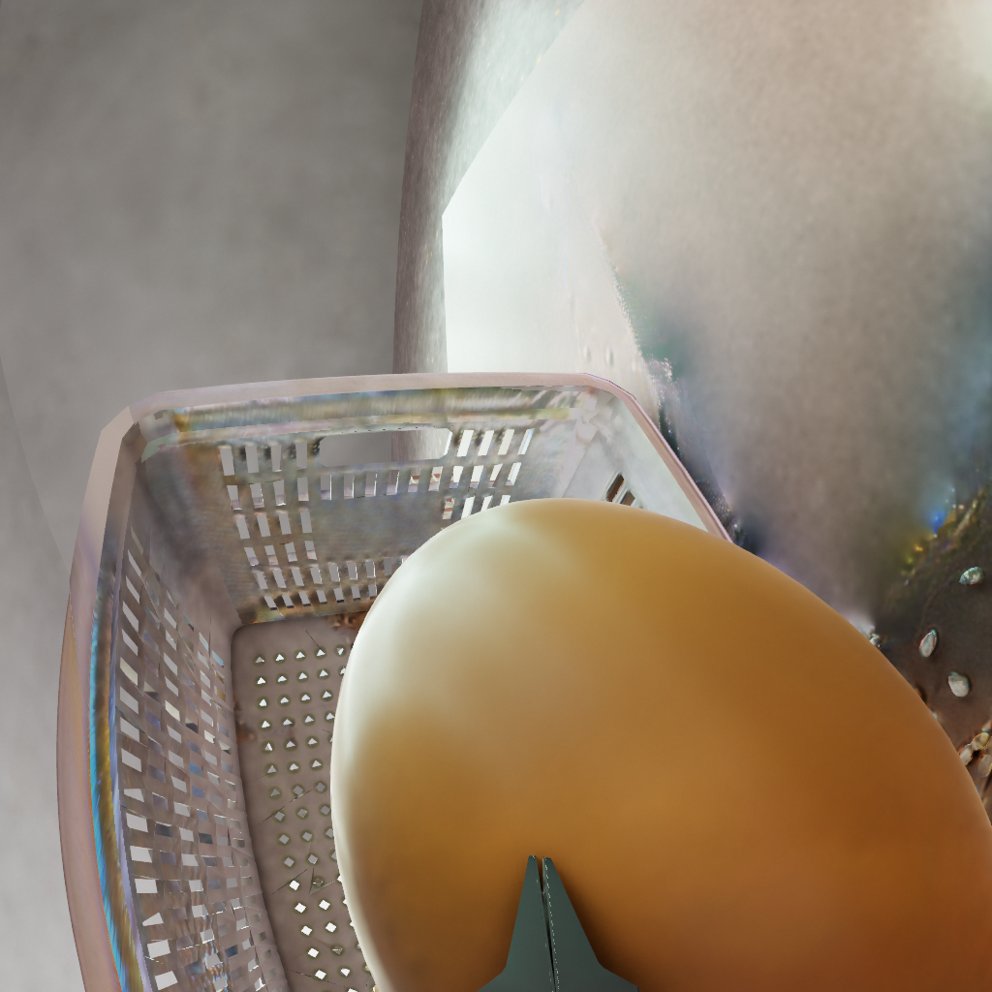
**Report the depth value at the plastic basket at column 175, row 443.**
about 27.7 centimetres

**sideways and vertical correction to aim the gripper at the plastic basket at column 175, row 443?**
21.2 centimetres left, 4.7 centimetres up

